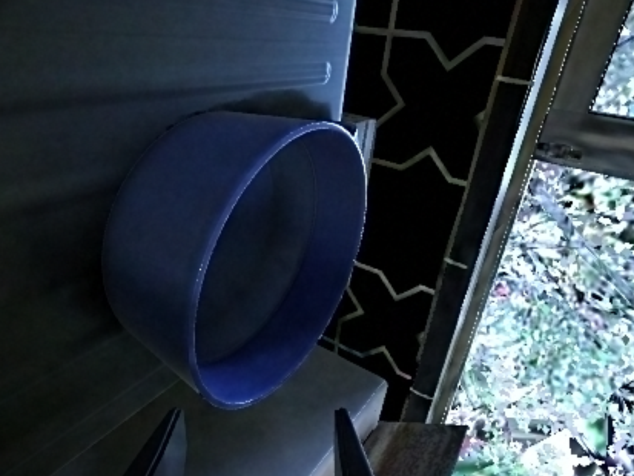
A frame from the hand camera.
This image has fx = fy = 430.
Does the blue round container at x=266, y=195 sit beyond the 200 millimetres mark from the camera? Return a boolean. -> False
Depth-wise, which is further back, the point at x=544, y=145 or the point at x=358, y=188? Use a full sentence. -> Looking at the point at x=544, y=145 and the point at x=358, y=188, the one further back is the point at x=544, y=145.
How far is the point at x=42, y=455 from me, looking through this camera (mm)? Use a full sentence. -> The depth at the point at x=42, y=455 is 149 millimetres.
